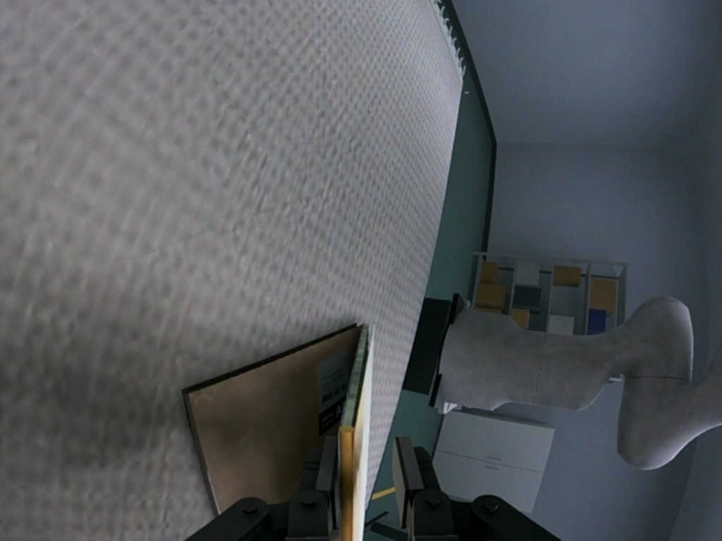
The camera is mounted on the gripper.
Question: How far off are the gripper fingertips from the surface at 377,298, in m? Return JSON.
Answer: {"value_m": 0.172}

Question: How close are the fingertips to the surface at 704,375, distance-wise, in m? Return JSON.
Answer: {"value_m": 0.430}

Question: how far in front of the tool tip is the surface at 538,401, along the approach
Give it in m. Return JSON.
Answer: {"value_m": 0.272}

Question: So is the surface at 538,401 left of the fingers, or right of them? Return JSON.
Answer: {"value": "right"}

